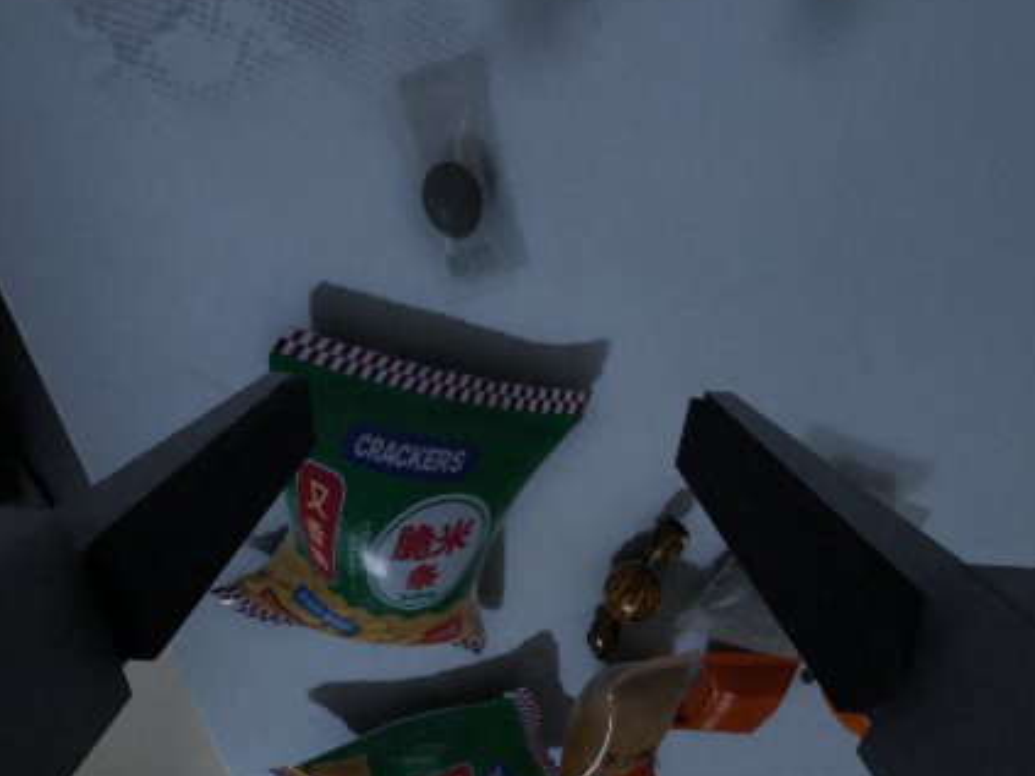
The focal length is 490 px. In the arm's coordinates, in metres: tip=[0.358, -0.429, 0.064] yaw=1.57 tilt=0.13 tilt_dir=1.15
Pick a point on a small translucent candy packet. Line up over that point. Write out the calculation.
Small translucent candy packet: pixel (466, 219)
Going straight down, the gripper lands at: (465, 296)
Error right in the picture ≈ -0.001 m
Error up in the picture ≈ 0.024 m
Picture right, in the arm's axes = (cos(yaw), sin(yaw)) = (cos(1.57), sin(1.57)) = (0.001, 1.000)
Picture up, in the arm's axes = (-sin(yaw), cos(yaw)) = (-1.000, 0.001)
Move = error right * picture right + error up * picture up = -0.001 * (0.001, 1.000) + 0.024 * (-1.000, 0.001) = (-0.024, -0.001) m
Target = tip + move = (0.358, -0.429) + (-0.024, -0.001) = (0.334, -0.430) m
Length of the move = sqrt((-0.024)^2 + (-0.001)^2) = 0.024 m
Lined up already (within 0.02 m)? 0.024 >= 0.02, so no
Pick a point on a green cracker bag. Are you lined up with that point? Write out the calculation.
Green cracker bag: pixel (385, 463)
Going straight down, the gripper lands at: (465, 296)
Error right in the picture ≈ -0.025 m
Error up in the picture ≈ -0.042 m
Picture right, in the arm's axes = (cos(yaw), sin(yaw)) = (cos(1.57), sin(1.57)) = (0.001, 1.000)
Picture up, in the arm's axes = (-sin(yaw), cos(yaw)) = (-1.000, 0.001)
Move = error right * picture right + error up * picture up = -0.025 * (0.001, 1.000) + (-0.042) * (-1.000, 0.001) = (0.042, -0.025) m
Target = tip + move = (0.358, -0.429) + (0.042, -0.025) = (0.400, -0.454) m
Length of the move = sqrt(0.042^2 + (-0.025)^2) = 0.049 m
Lined up (within 0.02 m)? 0.049 >= 0.02, so no
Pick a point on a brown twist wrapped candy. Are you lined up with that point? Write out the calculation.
Brown twist wrapped candy: pixel (632, 578)
Going straight down, the gripper lands at: (465, 296)
Error right in the picture ≈ 0.069 m
Error up in the picture ≈ -0.110 m
Picture right, in the arm's axes = (cos(yaw), sin(yaw)) = (cos(1.57), sin(1.57)) = (0.001, 1.000)
Picture up, in the arm's axes = (-sin(yaw), cos(yaw)) = (-1.000, 0.001)
Move = error right * picture right + error up * picture up = 0.069 * (0.001, 1.000) + (-0.110) * (-1.000, 0.001) = (0.110, 0.069) m
Target = tip + move = (0.358, -0.429) + (0.110, 0.069) = (0.468, -0.360) m
Length of the move = sqrt(0.110^2 + 0.069^2) = 0.130 m
Lined up (within 0.02 m)? 0.130 >= 0.02, so no
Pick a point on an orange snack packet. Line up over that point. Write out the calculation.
Orange snack packet: pixel (752, 679)
Going straight down, the gripper lands at: (465, 296)
Error right in the picture ≈ 0.141 m
Error up in the picture ≈ -0.179 m
Picture right, in the arm's axes = (cos(yaw), sin(yaw)) = (cos(1.57), sin(1.57)) = (0.001, 1.000)
Picture up, in the arm's axes = (-sin(yaw), cos(yaw)) = (-1.000, 0.001)
Move = error right * picture right + error up * picture up = 0.141 * (0.001, 1.000) + (-0.179) * (-1.000, 0.001) = (0.179, 0.141) m
Target = tip + move = (0.358, -0.429) + (0.179, 0.141) = (0.537, -0.288) m
Length of the move = sqrt(0.179^2 + 0.141^2) = 0.228 m
Lined up already (within 0.02 m)? 0.228 >= 0.02, so no
